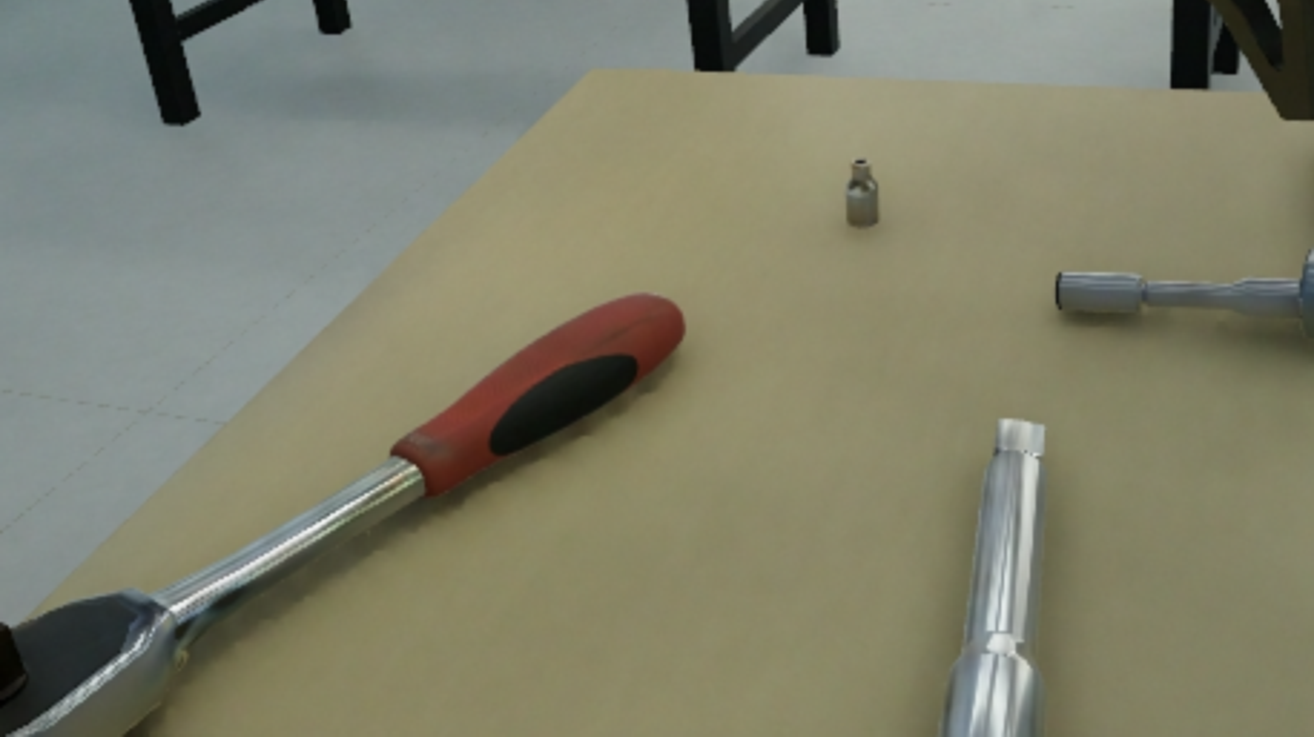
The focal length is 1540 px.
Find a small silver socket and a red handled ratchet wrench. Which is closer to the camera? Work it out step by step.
Small silver socket: pixel (859, 213), depth ≈ 54.0 cm
Red handled ratchet wrench: pixel (107, 686), depth ≈ 33.6 cm
Comparison: 33.6 < 54.0
Closer: red handled ratchet wrench
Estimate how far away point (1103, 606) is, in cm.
35.6
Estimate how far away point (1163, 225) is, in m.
0.52
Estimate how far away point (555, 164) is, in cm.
62.1
